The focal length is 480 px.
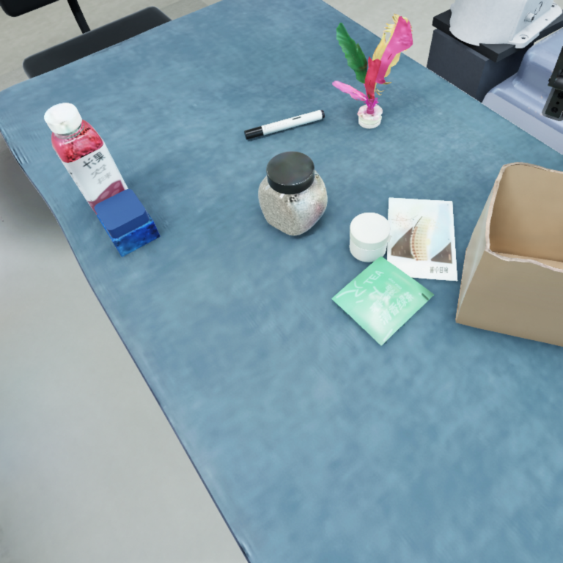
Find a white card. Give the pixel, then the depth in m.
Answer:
(430, 252), 0.667 m

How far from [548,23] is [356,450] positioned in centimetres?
89.5

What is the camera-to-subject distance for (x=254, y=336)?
0.620 metres

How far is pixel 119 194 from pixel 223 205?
15.5cm

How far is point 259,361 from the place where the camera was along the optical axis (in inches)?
23.60

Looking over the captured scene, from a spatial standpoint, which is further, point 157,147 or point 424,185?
point 157,147

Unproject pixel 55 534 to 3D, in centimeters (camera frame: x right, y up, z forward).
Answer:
(-56.7, -63.5, 119.8)

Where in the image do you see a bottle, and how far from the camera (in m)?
[94, 185], 0.672 m

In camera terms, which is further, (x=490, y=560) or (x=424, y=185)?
(x=424, y=185)

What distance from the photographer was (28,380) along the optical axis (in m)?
1.437

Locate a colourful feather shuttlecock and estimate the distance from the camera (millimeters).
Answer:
(382, 70), 733 millimeters

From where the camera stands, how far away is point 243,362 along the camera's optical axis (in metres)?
0.600

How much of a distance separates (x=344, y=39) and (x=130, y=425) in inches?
43.87

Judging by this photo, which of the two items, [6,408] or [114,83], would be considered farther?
[6,408]

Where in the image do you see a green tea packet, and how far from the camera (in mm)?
(368, 299), 621 mm

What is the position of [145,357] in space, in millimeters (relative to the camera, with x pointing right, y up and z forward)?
(-175, -98, 615)

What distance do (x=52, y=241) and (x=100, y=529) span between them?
39.66 inches

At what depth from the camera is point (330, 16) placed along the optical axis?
1024mm

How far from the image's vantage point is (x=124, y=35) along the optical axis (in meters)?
1.594

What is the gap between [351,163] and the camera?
0.778m

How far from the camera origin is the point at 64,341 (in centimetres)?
150.0
